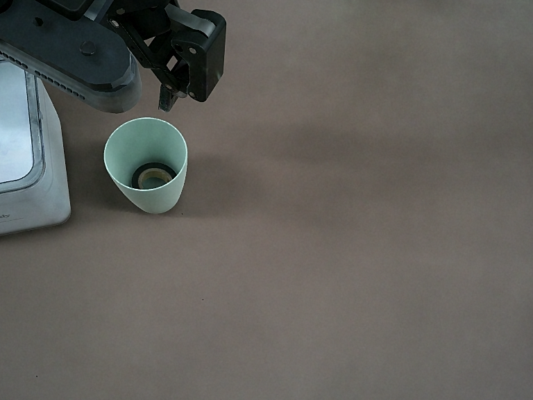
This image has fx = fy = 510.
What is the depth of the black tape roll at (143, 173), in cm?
55.9
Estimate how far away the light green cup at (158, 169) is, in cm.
51.6
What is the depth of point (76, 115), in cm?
62.5
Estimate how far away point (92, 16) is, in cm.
20.8
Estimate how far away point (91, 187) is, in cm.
59.2
